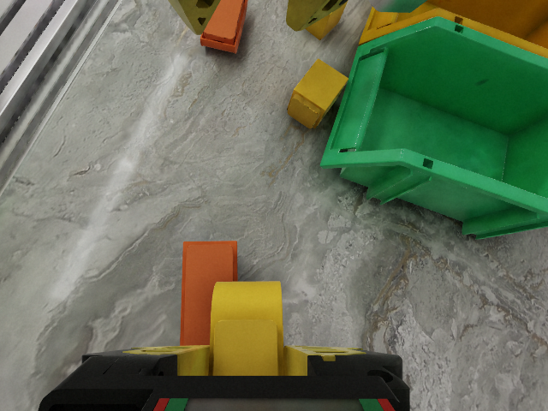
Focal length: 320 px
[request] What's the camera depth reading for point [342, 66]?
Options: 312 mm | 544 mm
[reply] 312 mm
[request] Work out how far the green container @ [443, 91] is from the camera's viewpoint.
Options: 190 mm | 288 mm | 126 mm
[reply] 288 mm
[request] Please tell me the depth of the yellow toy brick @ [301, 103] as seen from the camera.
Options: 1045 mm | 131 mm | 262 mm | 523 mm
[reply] 262 mm
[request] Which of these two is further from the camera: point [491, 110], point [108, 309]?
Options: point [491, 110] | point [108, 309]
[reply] point [491, 110]
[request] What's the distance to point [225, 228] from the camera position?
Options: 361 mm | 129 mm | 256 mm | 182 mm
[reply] 256 mm
